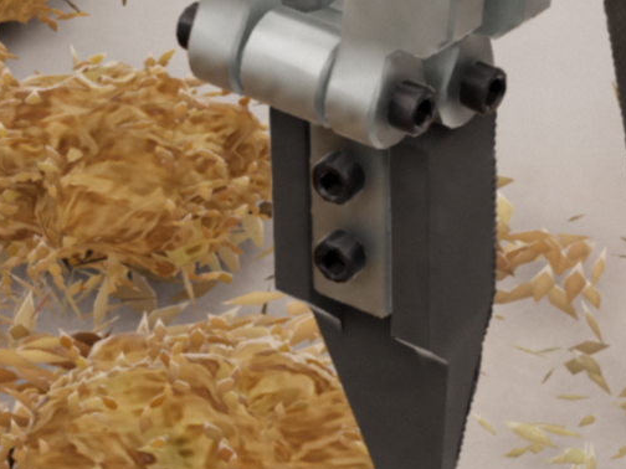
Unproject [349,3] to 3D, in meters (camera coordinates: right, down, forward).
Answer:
(0.004, -0.023, 0.456)

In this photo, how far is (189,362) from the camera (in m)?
0.653

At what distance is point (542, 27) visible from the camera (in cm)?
76.8

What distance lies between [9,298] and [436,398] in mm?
213

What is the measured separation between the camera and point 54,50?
76.3 centimetres

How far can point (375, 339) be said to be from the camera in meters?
0.499

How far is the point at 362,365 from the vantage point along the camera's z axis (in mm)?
504

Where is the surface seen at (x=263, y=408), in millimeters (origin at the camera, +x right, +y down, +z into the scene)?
(-7, 25, 653)

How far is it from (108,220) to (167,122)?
2.0cm

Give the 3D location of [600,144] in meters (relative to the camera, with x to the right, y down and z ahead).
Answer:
(0.046, -0.014, 0.741)

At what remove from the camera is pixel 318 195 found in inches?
19.07

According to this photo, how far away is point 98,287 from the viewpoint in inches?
27.99

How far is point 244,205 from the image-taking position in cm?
70.4

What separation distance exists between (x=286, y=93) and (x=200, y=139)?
0.786 ft

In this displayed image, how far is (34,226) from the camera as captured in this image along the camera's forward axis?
699 millimetres

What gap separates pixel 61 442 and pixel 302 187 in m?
0.167

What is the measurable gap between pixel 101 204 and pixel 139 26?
83mm
